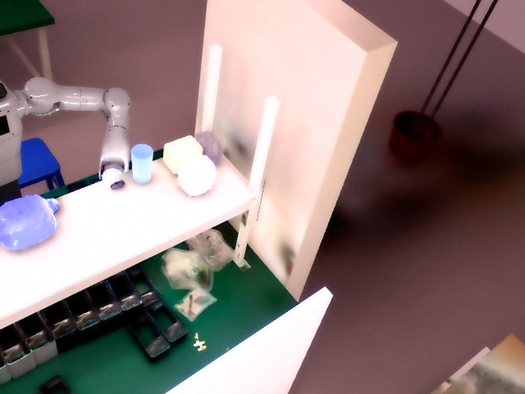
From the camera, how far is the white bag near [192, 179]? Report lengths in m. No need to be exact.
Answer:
Estimated at 1.9 m.
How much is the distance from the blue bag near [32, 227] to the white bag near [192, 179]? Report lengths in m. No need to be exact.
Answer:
About 0.5 m.
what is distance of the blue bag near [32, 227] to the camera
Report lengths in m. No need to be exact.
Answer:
About 1.7 m.
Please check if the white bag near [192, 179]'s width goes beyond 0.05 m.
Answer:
Yes.
